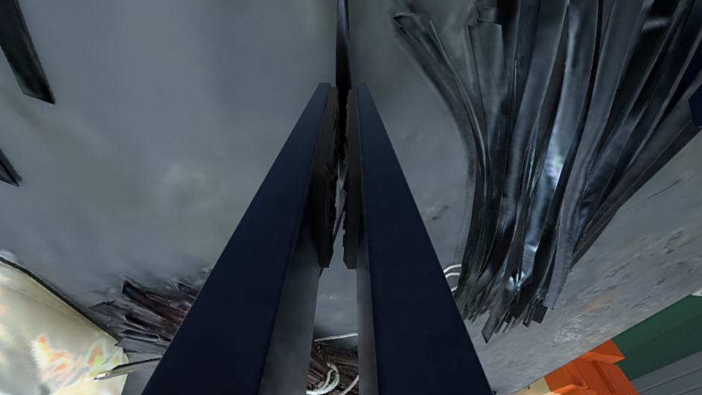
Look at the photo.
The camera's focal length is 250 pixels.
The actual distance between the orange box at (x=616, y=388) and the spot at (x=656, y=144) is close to 160.0cm.
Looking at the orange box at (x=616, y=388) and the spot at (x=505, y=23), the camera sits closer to the spot at (x=505, y=23).
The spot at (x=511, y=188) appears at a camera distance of 12.0cm.
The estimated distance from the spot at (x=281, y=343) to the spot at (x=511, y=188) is 12.8cm.
